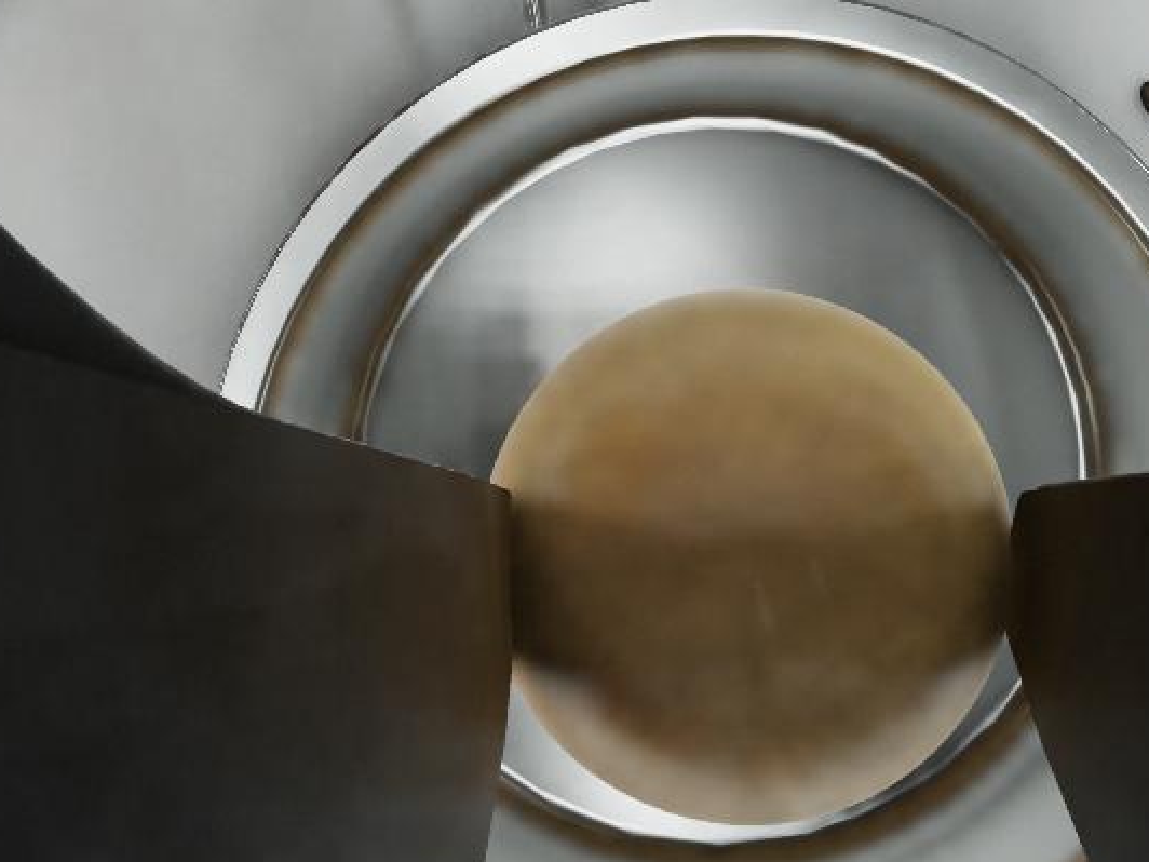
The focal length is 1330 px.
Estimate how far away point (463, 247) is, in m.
0.147
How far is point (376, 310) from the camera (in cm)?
14.6
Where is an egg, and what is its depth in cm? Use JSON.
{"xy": [785, 456], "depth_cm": 8.6}
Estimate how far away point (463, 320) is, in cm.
14.8
